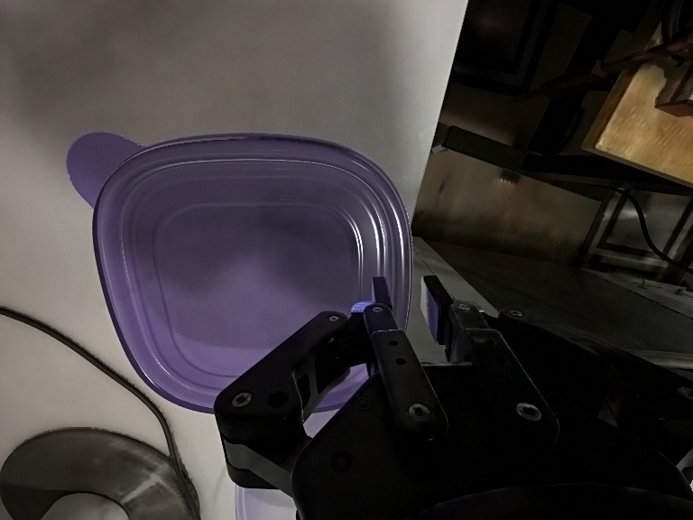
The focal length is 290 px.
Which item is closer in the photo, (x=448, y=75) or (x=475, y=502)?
(x=475, y=502)

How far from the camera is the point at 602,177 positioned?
0.659 m

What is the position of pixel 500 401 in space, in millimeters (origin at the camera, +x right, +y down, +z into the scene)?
(37, 34, 70)

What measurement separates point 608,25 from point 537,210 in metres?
0.569

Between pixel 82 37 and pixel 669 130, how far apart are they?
2.037 ft

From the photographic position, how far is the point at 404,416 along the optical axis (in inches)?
2.64

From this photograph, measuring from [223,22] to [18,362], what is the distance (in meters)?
0.326

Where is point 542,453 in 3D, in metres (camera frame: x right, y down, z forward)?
(0.043, 0.043, 0.064)

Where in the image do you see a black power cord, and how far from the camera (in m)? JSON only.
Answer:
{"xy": [650, 242], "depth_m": 0.641}

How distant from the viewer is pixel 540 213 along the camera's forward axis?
3.763 feet

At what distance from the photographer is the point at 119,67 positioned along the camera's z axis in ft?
0.610

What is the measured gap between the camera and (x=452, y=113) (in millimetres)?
1027

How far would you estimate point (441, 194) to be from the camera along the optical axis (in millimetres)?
1117

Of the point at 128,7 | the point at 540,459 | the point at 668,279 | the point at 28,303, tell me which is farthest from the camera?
the point at 668,279

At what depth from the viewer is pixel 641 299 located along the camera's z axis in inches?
32.34

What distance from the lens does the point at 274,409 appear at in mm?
75

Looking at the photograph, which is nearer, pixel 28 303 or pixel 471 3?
pixel 28 303

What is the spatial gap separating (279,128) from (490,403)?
19.6 cm
